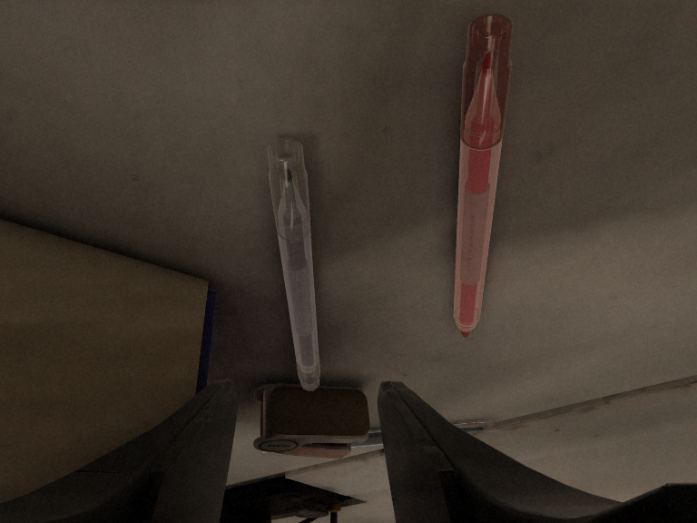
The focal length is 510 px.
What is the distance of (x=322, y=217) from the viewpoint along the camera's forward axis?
0.169 metres

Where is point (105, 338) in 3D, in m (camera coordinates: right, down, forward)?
(-0.076, 0.024, 0.155)

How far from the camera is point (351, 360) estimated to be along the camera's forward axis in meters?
0.256

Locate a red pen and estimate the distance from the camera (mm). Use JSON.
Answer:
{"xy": [466, 318], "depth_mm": 208}

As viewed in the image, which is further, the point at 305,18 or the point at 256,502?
the point at 256,502

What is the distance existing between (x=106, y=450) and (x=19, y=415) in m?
0.025

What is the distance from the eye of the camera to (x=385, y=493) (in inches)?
18.91

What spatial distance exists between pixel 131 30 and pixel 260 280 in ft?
0.338

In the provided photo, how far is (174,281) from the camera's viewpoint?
0.594 ft

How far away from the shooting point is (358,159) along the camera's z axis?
149 mm

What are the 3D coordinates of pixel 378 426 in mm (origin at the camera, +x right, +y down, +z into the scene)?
(20, 109, 338)

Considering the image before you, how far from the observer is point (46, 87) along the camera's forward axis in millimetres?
122

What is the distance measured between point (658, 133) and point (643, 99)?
1.6cm

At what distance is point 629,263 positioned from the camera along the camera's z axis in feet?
0.664

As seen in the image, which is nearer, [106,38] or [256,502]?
[106,38]

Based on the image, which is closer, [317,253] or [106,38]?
[106,38]

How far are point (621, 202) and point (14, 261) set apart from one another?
0.638 feet

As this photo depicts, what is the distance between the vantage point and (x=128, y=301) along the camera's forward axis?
0.545 feet

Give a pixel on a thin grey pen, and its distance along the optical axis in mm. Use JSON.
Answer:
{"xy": [302, 262], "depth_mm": 170}
